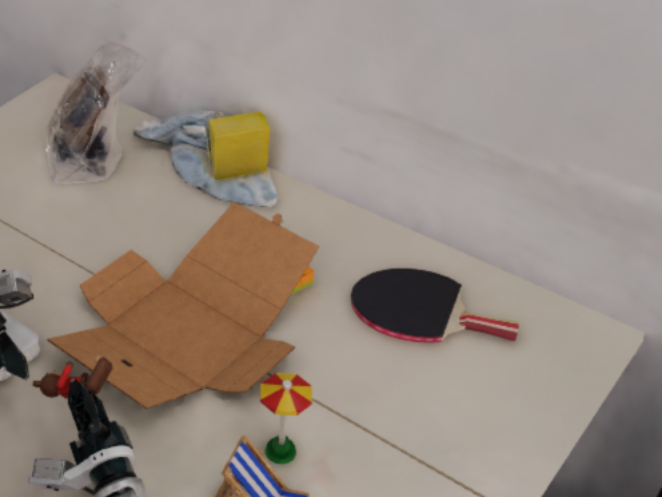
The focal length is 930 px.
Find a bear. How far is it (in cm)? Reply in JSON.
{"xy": [62, 388], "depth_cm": 112.5}
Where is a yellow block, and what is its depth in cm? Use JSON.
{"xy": [251, 140], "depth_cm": 162.2}
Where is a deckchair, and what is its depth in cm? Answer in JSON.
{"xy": [244, 472], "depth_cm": 110.9}
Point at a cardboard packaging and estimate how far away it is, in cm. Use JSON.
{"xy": [250, 273], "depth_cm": 143.0}
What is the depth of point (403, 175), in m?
1.53
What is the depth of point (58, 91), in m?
1.88
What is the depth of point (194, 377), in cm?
131.5
